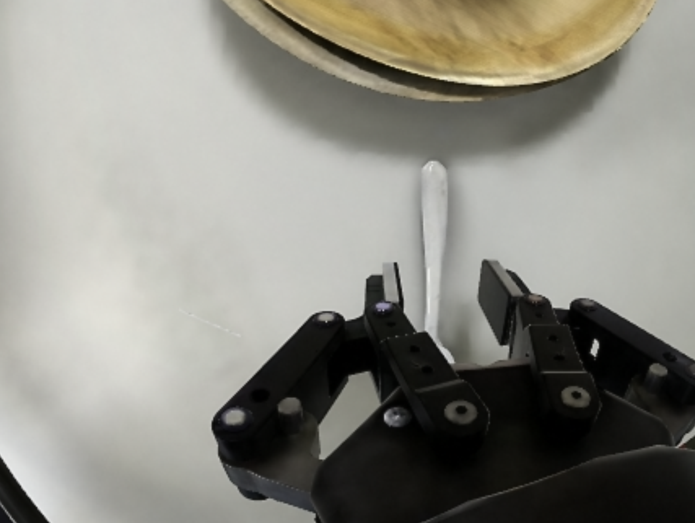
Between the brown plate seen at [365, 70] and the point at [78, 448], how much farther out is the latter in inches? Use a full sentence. Along the depth axis, the point at [78, 448] lies beyond the brown plate seen at [365, 70] by 7.5 inches.
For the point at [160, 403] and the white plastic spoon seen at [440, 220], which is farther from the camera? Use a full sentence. Of the point at [160, 403] and the white plastic spoon seen at [440, 220], the one sitting further away is the point at [160, 403].
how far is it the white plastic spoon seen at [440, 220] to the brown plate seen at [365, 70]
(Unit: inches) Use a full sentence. A string stretched from the white plastic spoon seen at [440, 220] to the brown plate seen at [365, 70] would measure 3.6 inches.
